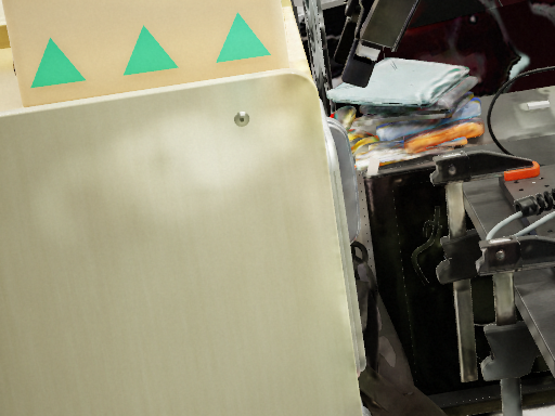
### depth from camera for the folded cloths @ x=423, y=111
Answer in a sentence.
I'd say 282.2 centimeters.

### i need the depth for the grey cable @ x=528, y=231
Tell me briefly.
157.6 centimeters.

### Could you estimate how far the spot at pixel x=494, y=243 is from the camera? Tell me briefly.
156.4 centimeters or so.

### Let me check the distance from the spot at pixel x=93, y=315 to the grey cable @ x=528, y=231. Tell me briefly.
approx 53.4 centimeters

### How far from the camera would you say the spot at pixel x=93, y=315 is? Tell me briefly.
Looks like 116.6 centimeters.

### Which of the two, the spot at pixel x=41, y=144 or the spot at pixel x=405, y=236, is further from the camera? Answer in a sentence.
The spot at pixel x=405, y=236 sits farther back.

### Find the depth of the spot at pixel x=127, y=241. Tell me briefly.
Depth: 115.1 centimeters.

